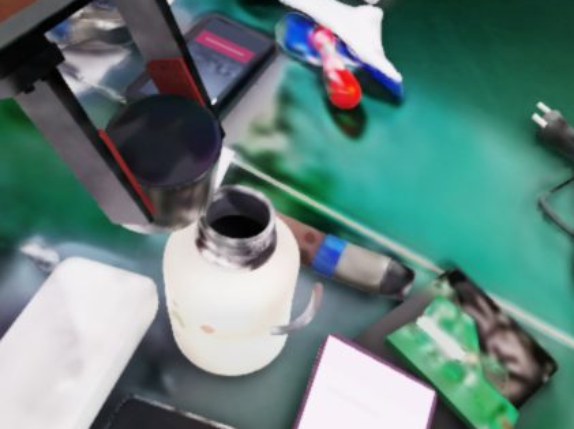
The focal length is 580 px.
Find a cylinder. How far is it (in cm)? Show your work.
Location: (187, 140)
Endpoints: (156, 94), (182, 228)
Size in the image = √((182 - 156)² + (228 - 94)²) = 136 px
True size ≈ 6.3 cm
Distance from the camera = focal length × true size / size in the image = 580 × 6.3 / 136 = 26.9 cm
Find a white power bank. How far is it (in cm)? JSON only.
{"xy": [14, 394], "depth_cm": 31.2}
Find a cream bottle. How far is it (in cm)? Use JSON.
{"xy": [239, 309], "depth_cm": 31.1}
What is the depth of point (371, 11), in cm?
66.3
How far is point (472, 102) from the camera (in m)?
0.60
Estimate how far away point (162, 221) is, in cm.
26.1
